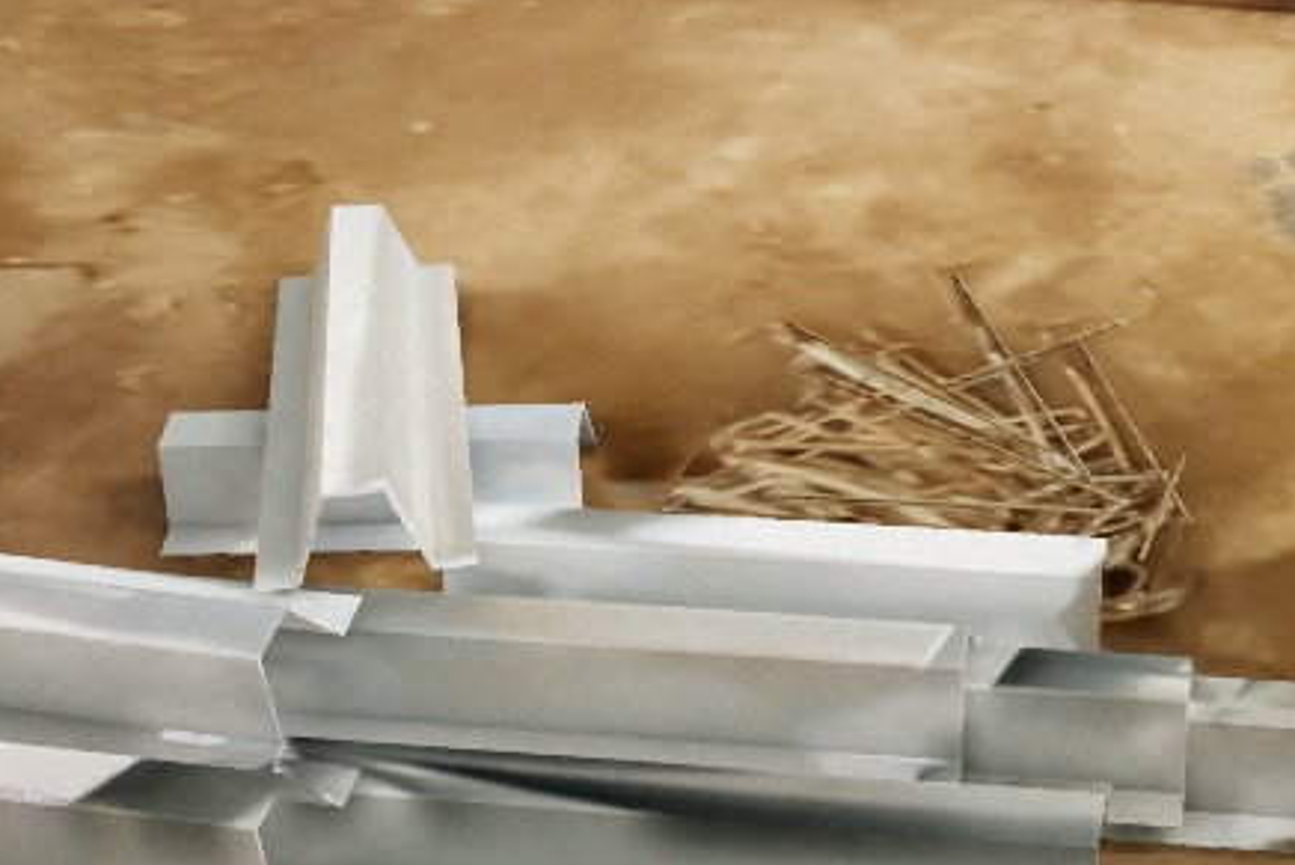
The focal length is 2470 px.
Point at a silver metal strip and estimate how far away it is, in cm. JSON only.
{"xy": [399, 414], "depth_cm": 93.1}
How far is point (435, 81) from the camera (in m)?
1.254
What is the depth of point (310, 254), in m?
1.141
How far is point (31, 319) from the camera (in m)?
1.109
